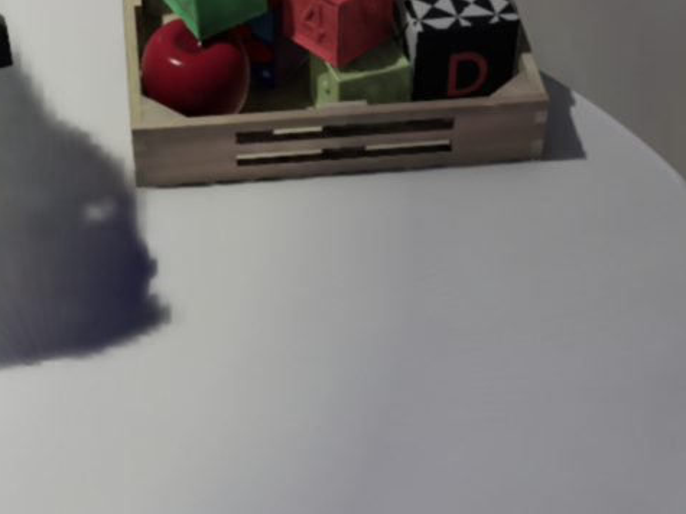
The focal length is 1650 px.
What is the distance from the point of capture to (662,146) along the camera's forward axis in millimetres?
1711

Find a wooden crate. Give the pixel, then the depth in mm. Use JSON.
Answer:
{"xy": [236, 145], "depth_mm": 1104}

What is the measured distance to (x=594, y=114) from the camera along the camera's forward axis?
1.19 meters

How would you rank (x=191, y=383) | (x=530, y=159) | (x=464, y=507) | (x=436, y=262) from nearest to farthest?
(x=464, y=507) → (x=191, y=383) → (x=436, y=262) → (x=530, y=159)

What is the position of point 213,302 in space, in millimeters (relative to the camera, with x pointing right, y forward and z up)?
(-82, 1046, -29)

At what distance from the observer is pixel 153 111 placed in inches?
43.15

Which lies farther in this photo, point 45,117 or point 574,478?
point 45,117

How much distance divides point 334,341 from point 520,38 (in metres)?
0.28

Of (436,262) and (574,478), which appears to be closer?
(574,478)

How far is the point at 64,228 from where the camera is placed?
109.0cm

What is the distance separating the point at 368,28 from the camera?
3.704 feet

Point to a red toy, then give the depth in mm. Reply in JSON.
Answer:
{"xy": [338, 13], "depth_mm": 1091}

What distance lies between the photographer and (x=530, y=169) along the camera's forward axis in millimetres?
1141

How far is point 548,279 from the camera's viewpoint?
106.7cm

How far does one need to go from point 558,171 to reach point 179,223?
0.864 feet

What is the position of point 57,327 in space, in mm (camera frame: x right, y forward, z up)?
(-177, 1029, -43)

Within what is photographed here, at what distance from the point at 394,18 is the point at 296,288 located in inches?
8.67

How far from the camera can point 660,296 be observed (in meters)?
1.06

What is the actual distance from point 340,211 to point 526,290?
5.48 inches
